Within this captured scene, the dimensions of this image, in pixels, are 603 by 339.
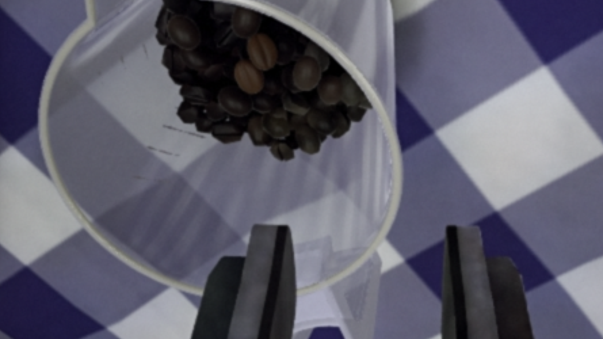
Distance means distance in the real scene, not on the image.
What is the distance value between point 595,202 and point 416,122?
70mm

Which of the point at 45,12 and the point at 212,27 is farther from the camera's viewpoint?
the point at 45,12

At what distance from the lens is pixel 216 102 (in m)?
0.231

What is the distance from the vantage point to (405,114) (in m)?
0.264

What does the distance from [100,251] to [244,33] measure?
149 mm

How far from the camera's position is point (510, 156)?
26.5cm

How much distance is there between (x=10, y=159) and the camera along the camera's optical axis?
307 millimetres

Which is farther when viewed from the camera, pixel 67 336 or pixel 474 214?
pixel 67 336

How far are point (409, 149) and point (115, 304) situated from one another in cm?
14.8

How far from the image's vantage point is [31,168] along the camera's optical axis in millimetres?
308

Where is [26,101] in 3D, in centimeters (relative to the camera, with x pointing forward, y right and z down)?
(29.1, -9.6, -2.4)

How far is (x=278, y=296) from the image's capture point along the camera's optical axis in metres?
0.135

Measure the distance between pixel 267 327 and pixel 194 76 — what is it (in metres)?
0.121

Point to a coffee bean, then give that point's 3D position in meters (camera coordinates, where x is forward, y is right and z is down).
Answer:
(264,45), at (0.211, -0.010, -0.033)

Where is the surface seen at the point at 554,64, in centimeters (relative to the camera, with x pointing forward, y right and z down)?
(24.3, 8.0, -3.3)

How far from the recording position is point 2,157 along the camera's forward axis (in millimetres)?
308

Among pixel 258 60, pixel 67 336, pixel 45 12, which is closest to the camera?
pixel 258 60

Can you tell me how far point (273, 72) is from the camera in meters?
0.224
